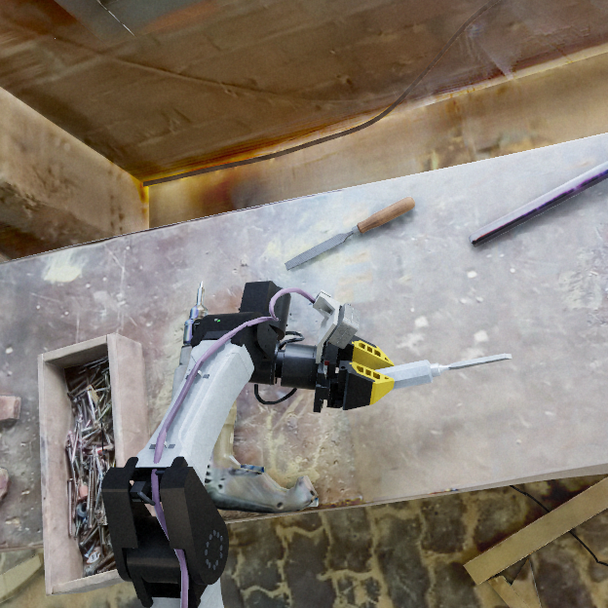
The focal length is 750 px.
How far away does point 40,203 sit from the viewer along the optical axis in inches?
70.73

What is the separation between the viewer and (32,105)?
1.808m

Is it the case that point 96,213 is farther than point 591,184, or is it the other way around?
point 96,213

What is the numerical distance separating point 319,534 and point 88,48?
3.910 ft

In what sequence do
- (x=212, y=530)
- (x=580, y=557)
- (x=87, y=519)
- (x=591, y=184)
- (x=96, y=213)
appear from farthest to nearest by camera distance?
(x=96, y=213) > (x=580, y=557) > (x=87, y=519) > (x=591, y=184) > (x=212, y=530)

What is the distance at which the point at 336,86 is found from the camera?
182.6cm

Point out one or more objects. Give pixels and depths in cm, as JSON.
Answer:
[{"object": "long flat tan strip", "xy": [590, 500], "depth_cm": 154.4}, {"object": "chisel", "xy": [425, 370], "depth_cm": 96.6}]

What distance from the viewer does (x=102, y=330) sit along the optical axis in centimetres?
127.8

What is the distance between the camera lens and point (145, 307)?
125.9 centimetres

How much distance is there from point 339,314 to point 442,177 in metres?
0.311

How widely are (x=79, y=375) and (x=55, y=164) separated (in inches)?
31.76

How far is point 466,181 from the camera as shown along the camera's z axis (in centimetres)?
110.1

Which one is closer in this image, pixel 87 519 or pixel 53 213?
pixel 87 519

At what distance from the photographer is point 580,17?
164.1cm

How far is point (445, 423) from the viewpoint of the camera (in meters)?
1.021

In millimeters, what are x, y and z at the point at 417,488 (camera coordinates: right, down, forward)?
(154, 243, 1014)

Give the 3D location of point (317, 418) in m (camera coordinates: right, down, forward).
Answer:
(0.022, 0.160, 1.095)

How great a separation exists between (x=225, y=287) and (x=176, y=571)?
0.527m
